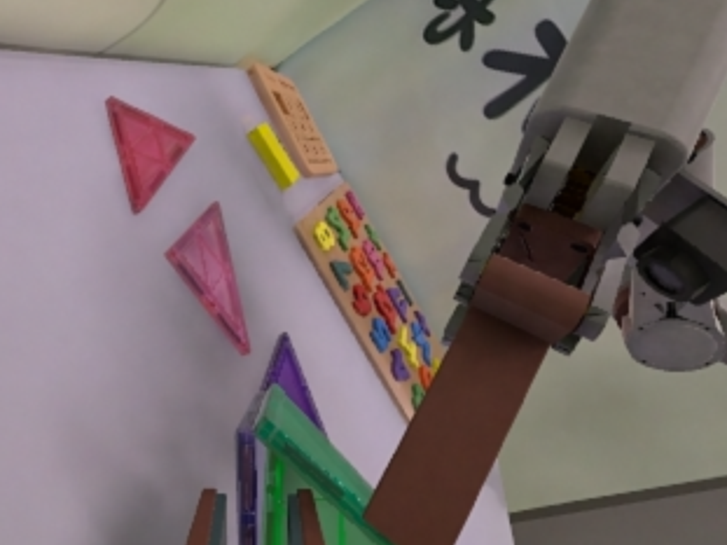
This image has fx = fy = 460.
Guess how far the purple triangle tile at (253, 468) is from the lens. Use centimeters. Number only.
13.7
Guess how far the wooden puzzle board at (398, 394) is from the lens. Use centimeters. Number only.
43.9
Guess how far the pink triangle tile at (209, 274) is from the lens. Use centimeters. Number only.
23.9
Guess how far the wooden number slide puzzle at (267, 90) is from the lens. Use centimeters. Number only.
44.5
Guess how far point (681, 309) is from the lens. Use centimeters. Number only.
43.1
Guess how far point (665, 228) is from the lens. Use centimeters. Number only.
16.1
